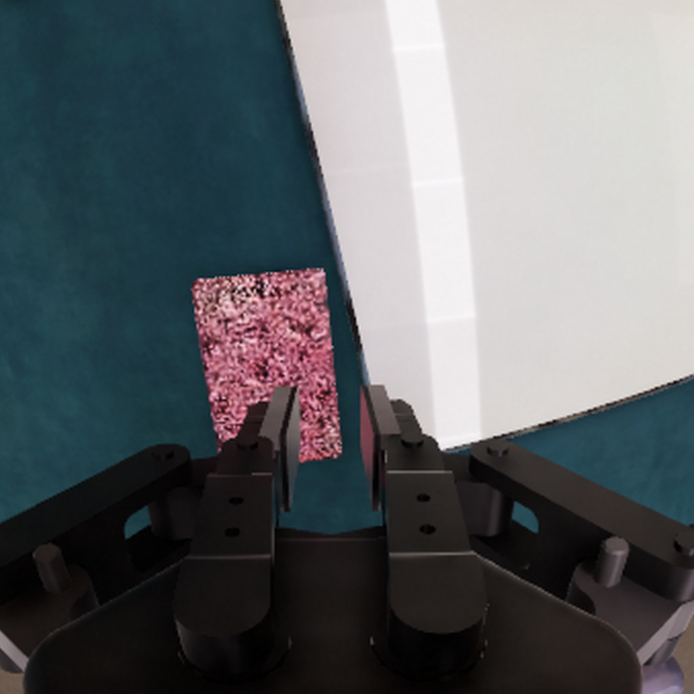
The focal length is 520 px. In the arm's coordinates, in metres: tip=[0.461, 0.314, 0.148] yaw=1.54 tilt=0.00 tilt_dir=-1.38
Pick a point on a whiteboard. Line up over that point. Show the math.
Whiteboard: pixel (604, 203)
Going straight down, the gripper lands at: (330, 353)
Gap right in the picture ≈ 0.122 m
Gap up in the picture ≈ 0.066 m
Picture right, in the arm's axes = (cos(yaw), sin(yaw)) = (cos(1.54), sin(1.54)) = (0.031, 1.000)
Picture up, in the arm's axes = (-sin(yaw), cos(yaw)) = (-1.000, 0.031)
Move = gap right * picture right + gap up * picture up = 0.122 * (0.031, 1.000) + 0.066 * (-1.000, 0.031) = (-0.062, 0.124) m
New position = tip + move = (0.461, 0.314) + (-0.062, 0.124) = (0.399, 0.438) m
Length of the move = sqrt((-0.062)^2 + 0.124^2) = 0.139 m
Lined up before the move (within 0.02 m)? 0.139 >= 0.02, so no
